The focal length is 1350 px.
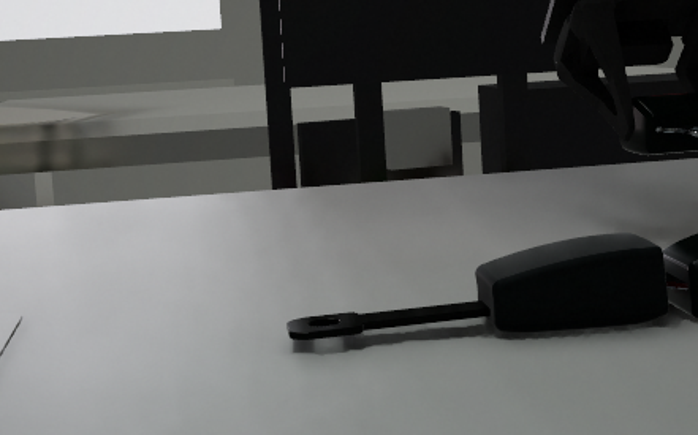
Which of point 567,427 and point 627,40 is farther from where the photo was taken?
point 627,40

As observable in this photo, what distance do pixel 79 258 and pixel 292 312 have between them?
24.7 cm

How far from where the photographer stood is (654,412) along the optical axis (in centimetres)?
43.6

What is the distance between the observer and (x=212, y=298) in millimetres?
681

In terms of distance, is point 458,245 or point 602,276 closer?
point 602,276

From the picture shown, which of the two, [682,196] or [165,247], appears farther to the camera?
[682,196]

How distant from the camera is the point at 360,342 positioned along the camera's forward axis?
56.3 centimetres

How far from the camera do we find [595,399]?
17.93 inches

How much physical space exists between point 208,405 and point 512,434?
11.6 centimetres

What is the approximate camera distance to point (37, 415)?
1.594 feet

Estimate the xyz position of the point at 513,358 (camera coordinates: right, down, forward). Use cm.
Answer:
(6.3, 5.4, 51.9)

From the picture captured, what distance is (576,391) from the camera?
467mm

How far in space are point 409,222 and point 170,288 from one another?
9.16 inches

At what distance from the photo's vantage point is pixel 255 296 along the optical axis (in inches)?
26.70

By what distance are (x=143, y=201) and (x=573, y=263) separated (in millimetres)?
628

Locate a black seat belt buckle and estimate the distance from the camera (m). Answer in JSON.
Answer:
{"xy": [610, 296], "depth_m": 0.549}

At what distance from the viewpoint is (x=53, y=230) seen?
0.977 meters

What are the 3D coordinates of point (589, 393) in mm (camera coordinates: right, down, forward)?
(83, 61, 464)
